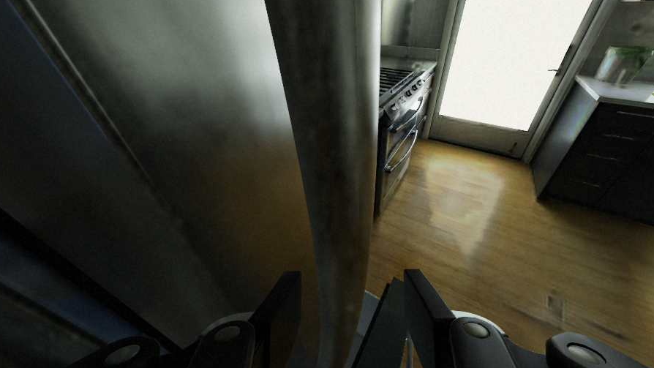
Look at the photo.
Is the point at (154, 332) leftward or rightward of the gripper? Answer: Looks like left.
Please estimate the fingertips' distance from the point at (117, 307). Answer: The point at (117, 307) is 13.9 inches away.
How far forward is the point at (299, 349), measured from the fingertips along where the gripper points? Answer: About 5.0 inches along the axis.
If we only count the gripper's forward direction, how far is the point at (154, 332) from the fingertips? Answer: About 9.3 inches, forward only.
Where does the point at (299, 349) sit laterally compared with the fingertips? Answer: 2.0 inches to the left, approximately.
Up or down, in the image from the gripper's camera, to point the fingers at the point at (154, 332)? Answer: Looks like down.
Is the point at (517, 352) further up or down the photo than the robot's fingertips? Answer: In the photo, the point at (517, 352) appears further down.
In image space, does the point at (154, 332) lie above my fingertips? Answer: No.
